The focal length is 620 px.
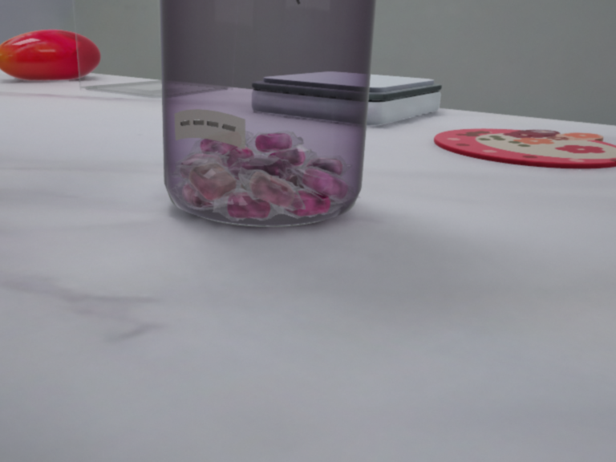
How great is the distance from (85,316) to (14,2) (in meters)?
1.918

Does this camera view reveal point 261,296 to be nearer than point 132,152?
Yes

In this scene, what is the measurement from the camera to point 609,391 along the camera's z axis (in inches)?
5.20

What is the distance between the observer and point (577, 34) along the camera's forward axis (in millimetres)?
1240

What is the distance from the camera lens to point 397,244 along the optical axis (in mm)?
214

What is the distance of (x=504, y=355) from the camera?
0.144 m

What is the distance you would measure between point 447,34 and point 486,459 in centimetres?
136.3

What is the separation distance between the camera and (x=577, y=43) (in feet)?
4.081

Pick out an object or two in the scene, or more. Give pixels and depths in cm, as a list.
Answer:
- red patterned coaster (460,140): 39.8 cm

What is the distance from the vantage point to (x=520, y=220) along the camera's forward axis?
9.72 inches

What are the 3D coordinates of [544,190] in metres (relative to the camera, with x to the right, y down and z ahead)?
(0.109, -0.019, 0.296)

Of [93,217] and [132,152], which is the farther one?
[132,152]

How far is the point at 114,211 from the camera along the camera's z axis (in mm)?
234

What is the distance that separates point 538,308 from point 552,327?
0.037ft

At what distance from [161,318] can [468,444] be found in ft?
0.255

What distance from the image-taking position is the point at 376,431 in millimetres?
114

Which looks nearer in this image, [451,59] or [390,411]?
[390,411]

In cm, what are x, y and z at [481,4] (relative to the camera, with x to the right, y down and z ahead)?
(35.9, -47.0, 131.3)
